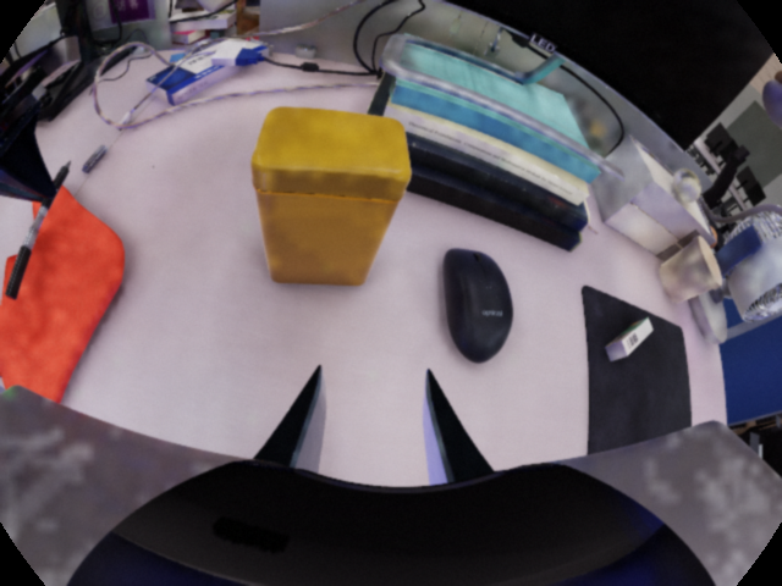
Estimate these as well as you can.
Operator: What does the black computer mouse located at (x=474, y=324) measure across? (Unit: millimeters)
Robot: 58 mm
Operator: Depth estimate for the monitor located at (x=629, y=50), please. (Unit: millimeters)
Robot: 186 mm
